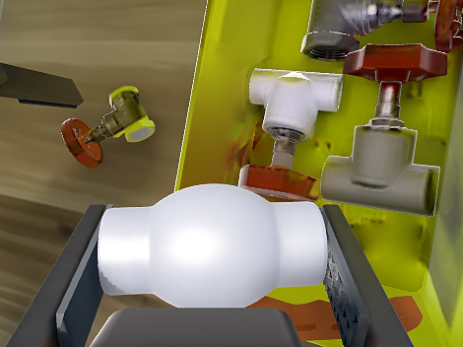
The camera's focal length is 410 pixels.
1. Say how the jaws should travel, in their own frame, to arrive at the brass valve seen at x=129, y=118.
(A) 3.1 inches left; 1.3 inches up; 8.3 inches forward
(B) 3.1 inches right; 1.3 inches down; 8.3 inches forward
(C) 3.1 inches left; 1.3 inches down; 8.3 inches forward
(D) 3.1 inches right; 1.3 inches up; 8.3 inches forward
(C) 3.1 inches left; 1.3 inches down; 8.3 inches forward
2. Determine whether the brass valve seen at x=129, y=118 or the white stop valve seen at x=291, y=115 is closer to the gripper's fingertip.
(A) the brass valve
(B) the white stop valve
(B) the white stop valve
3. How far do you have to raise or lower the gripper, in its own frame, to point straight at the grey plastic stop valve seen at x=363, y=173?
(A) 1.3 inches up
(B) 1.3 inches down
(B) 1.3 inches down
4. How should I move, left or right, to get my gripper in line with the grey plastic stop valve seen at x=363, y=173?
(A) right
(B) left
(A) right
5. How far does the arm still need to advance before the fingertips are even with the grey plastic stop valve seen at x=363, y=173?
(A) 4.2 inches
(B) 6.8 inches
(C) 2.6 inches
(A) 4.2 inches
